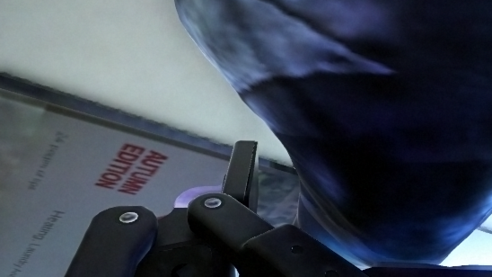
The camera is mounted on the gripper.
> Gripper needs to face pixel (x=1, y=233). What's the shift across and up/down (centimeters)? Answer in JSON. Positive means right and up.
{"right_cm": -16.6, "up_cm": -5.7}
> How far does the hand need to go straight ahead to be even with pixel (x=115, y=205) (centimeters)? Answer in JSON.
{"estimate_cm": 1.8}
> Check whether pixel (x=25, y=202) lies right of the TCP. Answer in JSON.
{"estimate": false}
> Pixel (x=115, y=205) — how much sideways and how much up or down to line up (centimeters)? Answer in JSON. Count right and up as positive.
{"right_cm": -10.7, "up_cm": -3.5}
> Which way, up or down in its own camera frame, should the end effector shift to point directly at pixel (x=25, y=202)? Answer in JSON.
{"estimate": "down"}
